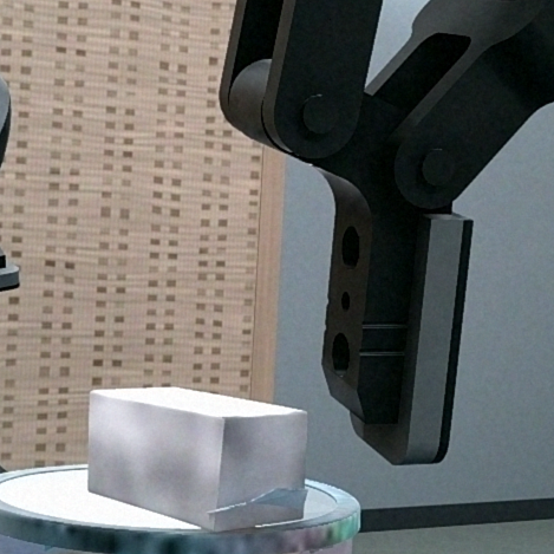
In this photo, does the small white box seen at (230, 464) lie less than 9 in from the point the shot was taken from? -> No
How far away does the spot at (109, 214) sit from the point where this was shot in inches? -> 62.1 in
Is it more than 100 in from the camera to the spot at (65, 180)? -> No
